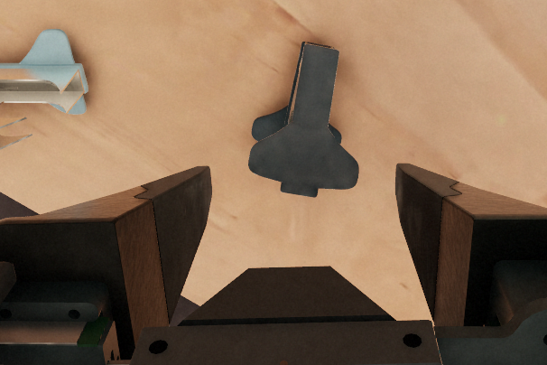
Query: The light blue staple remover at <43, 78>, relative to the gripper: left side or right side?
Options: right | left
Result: left
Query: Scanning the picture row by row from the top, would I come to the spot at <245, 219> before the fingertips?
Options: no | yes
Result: no
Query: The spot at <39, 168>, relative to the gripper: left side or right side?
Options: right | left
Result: left
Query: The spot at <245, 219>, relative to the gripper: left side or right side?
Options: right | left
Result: left
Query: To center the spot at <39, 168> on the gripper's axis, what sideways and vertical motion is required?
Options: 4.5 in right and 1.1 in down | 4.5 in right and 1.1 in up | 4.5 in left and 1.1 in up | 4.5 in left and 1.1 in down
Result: 4.5 in left and 1.1 in down
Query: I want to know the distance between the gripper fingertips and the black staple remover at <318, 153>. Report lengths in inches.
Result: 0.4 in
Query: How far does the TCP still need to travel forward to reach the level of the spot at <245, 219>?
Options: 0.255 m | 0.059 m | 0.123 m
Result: 0.059 m
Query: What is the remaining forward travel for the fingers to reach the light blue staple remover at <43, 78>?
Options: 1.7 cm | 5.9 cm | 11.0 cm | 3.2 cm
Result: 3.2 cm
